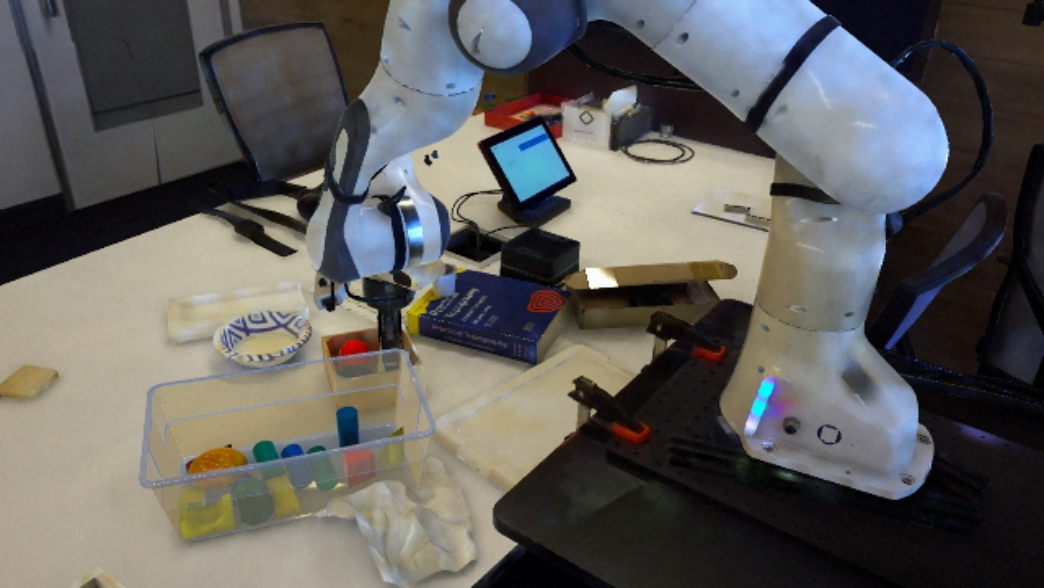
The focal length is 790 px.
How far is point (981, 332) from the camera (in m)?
2.405
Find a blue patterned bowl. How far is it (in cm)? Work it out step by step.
Position in the image: (266, 330)
Edge pixels: (214, 338), (309, 338)
Apparent size = 309 - 214 = 95 px
Physical size ~ 14.9 cm
Depth = focal length * physical size / apparent size = 790 * 14.9 / 95 = 123.9 cm
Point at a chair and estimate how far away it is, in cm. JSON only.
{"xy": [893, 319], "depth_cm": 109.5}
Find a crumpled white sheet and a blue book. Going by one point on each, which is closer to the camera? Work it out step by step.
Crumpled white sheet: at (400, 533), depth ~ 92.1 cm
Blue book: at (486, 317), depth ~ 134.2 cm
Compare the depths: 92.1 < 134.2
Closer: crumpled white sheet
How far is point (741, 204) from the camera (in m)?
1.942
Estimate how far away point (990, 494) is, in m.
0.837
